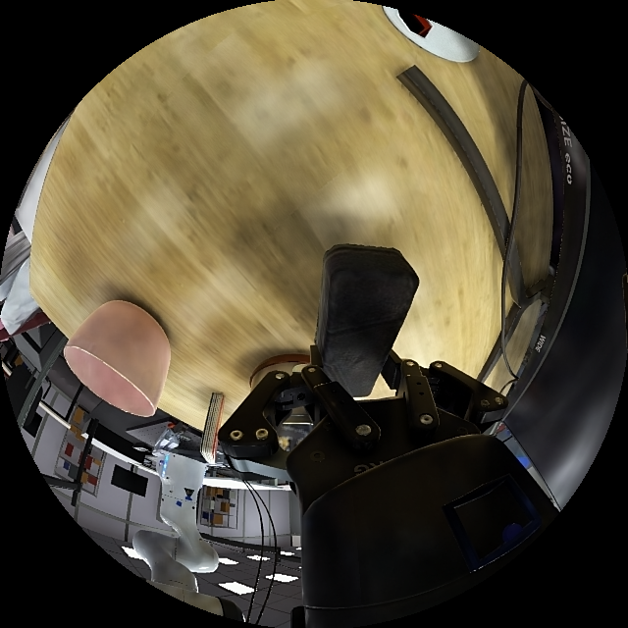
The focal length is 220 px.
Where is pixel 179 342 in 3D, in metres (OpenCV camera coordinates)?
(-0.167, 0.036, 0.233)

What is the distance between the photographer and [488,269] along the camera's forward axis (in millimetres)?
189

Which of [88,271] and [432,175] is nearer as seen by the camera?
[432,175]

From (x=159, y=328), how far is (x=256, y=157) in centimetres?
19.6

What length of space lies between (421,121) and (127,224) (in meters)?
0.261

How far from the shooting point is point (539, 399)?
196 millimetres

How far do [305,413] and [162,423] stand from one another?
1.684 feet

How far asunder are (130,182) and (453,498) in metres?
0.249

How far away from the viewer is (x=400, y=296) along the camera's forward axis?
10.9cm

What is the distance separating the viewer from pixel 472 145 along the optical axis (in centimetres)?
9.9

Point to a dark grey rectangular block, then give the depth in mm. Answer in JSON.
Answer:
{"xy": [363, 301], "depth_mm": 111}

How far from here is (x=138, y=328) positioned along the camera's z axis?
0.547 feet

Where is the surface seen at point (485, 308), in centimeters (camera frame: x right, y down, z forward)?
(22.7, -0.7, 22.7)

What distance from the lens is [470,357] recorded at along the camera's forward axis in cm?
29.5

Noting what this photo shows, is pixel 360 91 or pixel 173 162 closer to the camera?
pixel 360 91

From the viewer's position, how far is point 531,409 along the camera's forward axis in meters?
0.223

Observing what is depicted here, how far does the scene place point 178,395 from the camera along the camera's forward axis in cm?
31.8

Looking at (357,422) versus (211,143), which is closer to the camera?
(357,422)
